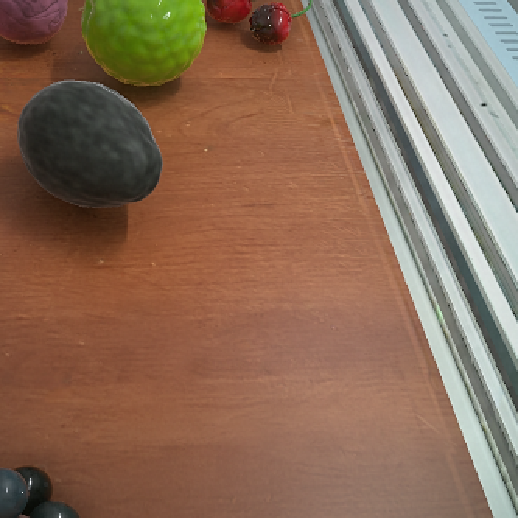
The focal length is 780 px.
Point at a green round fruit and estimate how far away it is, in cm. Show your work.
Position in the image: (126, 17)
Edge pixels: (80, 22), (204, 22)
Apparent span = 204 - 80 = 124 px
Real span ≈ 7.1 cm
Distance from the camera = focal length × real span / apparent span = 780 × 7.1 / 124 = 44.7 cm
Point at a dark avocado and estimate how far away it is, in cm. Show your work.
Position in the image: (64, 136)
Edge pixels: (90, 82), (90, 206)
Apparent span = 206 - 82 = 124 px
Real span ≈ 5.9 cm
Distance from the camera = focal length × real span / apparent span = 780 × 5.9 / 124 = 37.1 cm
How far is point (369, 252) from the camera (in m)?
0.388
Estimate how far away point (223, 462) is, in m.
0.301
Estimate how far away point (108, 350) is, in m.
0.335
